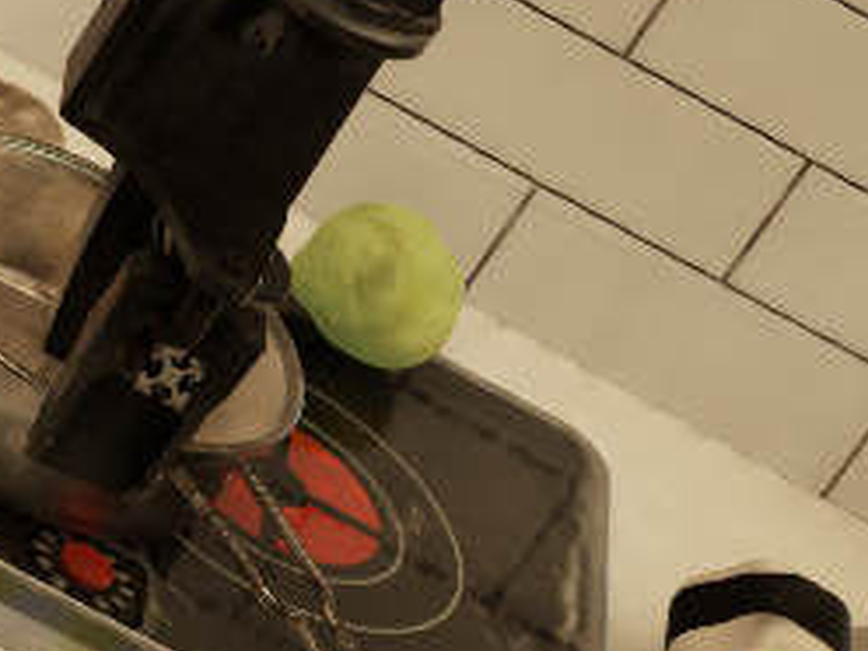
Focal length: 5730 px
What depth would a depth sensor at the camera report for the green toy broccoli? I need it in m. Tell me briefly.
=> Roughly 1.25 m from the viewpoint.
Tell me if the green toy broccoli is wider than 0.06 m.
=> no
